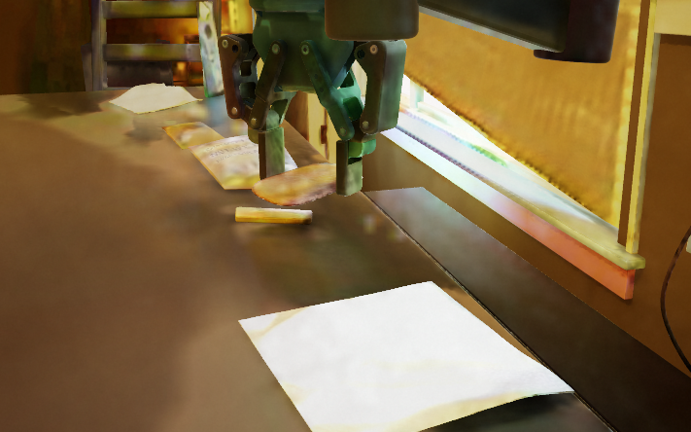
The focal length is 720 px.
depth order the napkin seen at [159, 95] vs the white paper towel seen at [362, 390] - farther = The napkin
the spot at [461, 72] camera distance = 207 cm
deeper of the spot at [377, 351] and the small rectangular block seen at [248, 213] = The small rectangular block seen at [248, 213]
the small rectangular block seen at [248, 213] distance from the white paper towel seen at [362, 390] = 38 cm
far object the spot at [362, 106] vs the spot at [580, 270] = The spot at [580, 270]
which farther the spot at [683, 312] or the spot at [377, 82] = The spot at [683, 312]
